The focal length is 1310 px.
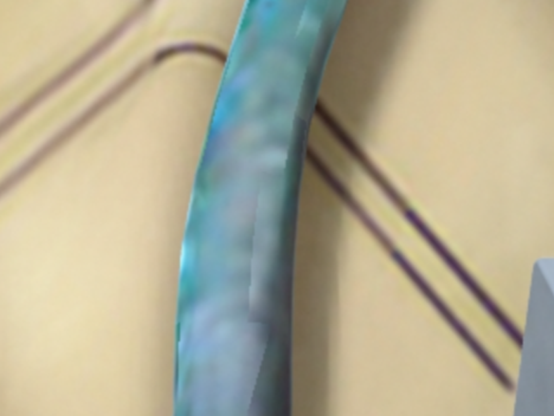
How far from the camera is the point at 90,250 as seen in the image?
5.53 inches

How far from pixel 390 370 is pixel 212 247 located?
0.03 m

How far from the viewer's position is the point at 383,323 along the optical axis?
5.56 inches

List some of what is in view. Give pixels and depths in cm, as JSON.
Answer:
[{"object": "teal handled pliers", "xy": [229, 305], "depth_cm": 12.8}]

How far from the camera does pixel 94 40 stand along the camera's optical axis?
0.15m

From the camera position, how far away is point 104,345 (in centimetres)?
13.8

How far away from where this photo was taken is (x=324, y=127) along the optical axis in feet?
0.48

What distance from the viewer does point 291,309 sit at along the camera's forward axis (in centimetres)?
13.3

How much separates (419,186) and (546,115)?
16 mm

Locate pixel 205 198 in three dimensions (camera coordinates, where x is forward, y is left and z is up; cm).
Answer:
(13.2, 0.7, 0.1)

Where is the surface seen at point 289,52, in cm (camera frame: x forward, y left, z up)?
(13.4, -0.1, 1.6)

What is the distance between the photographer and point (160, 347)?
139 millimetres

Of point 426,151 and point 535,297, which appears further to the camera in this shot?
point 426,151

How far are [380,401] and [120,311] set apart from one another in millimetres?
29

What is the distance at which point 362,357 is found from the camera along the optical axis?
0.460ft
